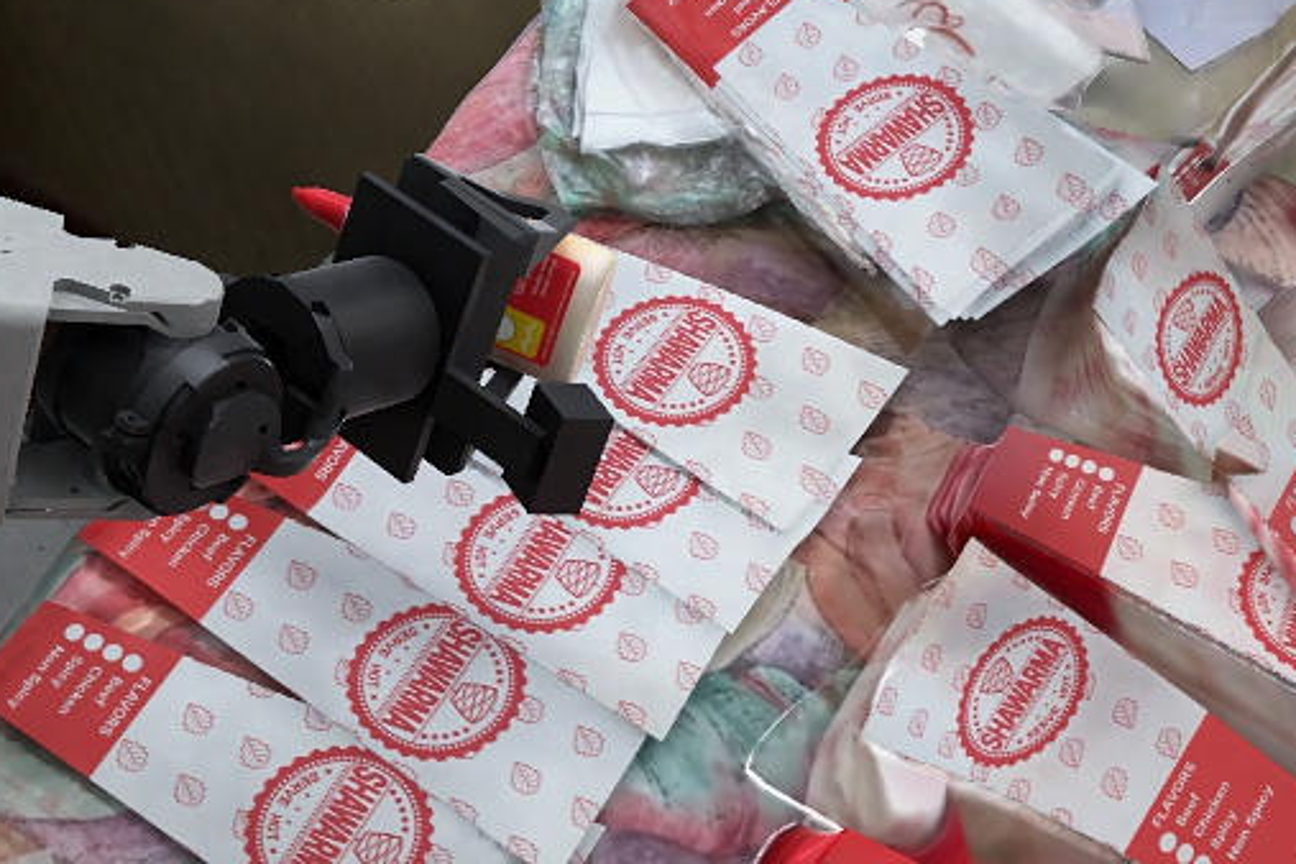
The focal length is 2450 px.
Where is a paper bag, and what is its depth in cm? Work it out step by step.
Position in the image: (190, 719)
Endpoints: (190, 851), (297, 700)
Apparent size = sqrt((297 - 190)**2 + (851 - 700)**2) = 185 px
Physical size ~ 7.9 cm
Depth = focal length * physical size / apparent size = 2450 * 7.9 / 185 = 104.6 cm
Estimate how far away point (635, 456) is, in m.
1.125
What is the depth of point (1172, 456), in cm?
110.5
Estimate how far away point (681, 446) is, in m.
1.124
